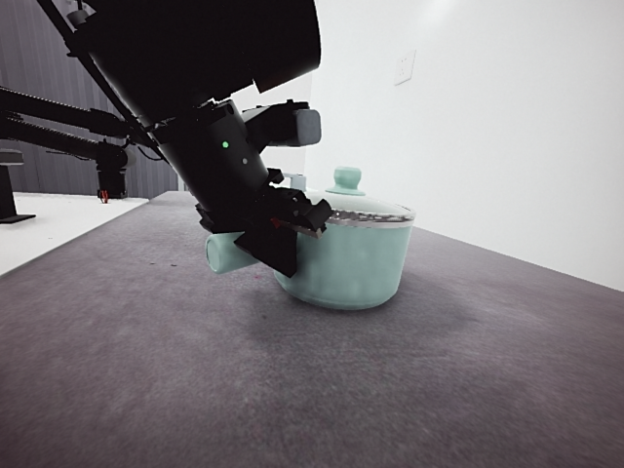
> Estimate how far from the lens the clear lid at (343, 199) is.
1. 835 millimeters 2. 451 millimeters 3. 244 millimeters
3
> Can you tell how far the spot at pixel (107, 453) is from the camera?
1. 109 millimeters 2. 178 millimeters 3. 67 millimeters
1
> The spot at pixel (400, 428) — depth?
1. 30 millimeters 2. 133 millimeters 3. 63 millimeters 4. 14 millimeters
2
> Is the spot at pixel (393, 378) in excess of 80 millimeters from the lens?
1. No 2. Yes
2
> What's the range from the camera to the spot at pixel (169, 366)?
1. 70 millimeters 2. 105 millimeters 3. 159 millimeters
3
